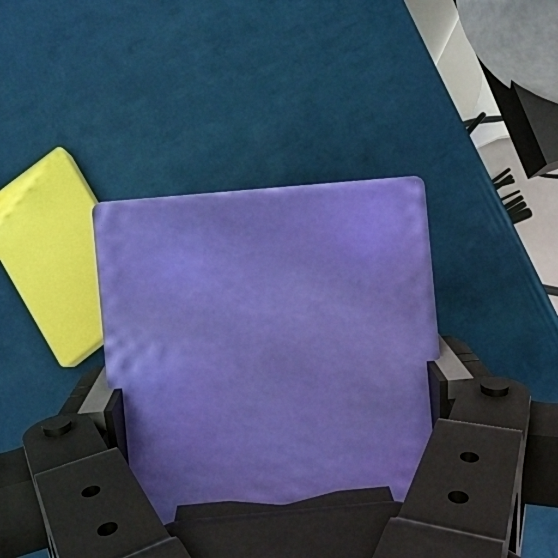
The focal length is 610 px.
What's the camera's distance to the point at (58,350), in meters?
Somewhere near 0.319 m.

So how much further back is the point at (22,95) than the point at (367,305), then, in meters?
Roughly 0.232 m.

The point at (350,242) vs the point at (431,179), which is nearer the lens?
The point at (350,242) is closest.

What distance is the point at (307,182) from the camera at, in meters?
Looks like 0.346 m.

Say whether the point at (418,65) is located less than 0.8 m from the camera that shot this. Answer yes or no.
Yes

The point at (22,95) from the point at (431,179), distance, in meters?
Best guess: 0.243 m.

